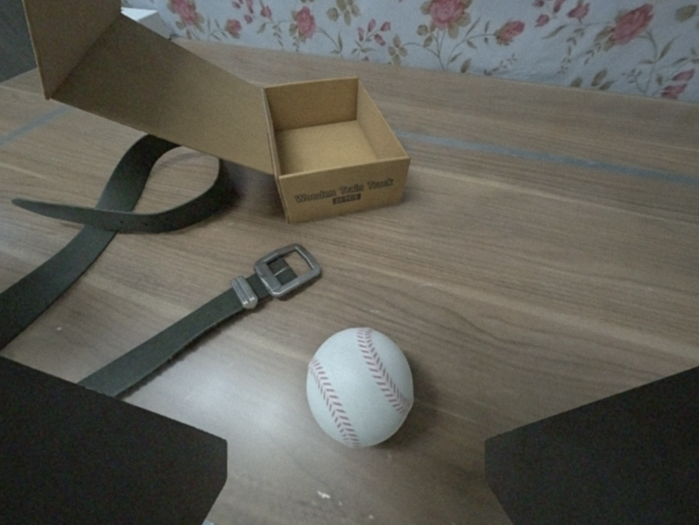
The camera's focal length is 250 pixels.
Comparing the white baseball at pixel (367,394) and the point at (411,53), the more distant object is the point at (411,53).
Comparing the brown cardboard box at pixel (157,79) and the black belt at pixel (118,198), the more distant object is the black belt.
Comparing the point at (215,136) and the point at (83,114), the more distant object is the point at (83,114).
Comparing the point at (492,163) and the point at (257,463), the more distant object is the point at (492,163).
